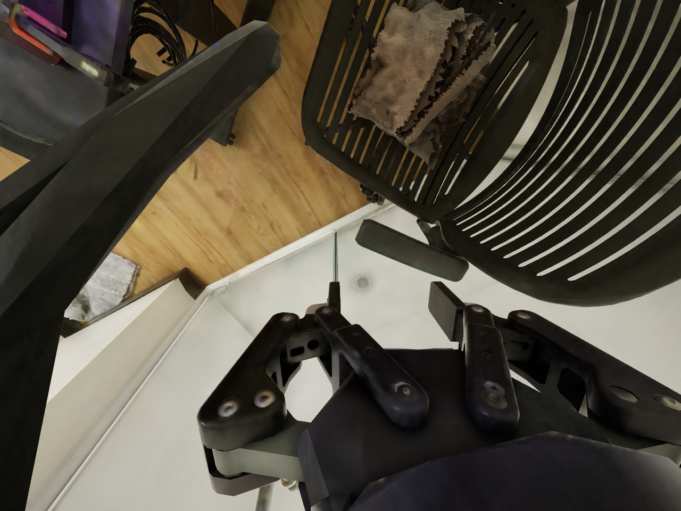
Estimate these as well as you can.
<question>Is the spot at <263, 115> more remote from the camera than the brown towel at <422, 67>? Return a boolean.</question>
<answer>true</answer>
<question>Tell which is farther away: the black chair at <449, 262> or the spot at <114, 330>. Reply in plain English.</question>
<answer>The spot at <114, 330> is more distant.</answer>
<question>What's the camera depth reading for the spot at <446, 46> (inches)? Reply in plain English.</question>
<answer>The spot at <446, 46> sits about 15.0 inches away.</answer>
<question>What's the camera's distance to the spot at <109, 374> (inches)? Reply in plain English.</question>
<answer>It's about 31.2 inches away.</answer>
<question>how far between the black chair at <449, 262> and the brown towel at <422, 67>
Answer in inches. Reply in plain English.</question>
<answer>Somewhere around 13.3 inches.</answer>
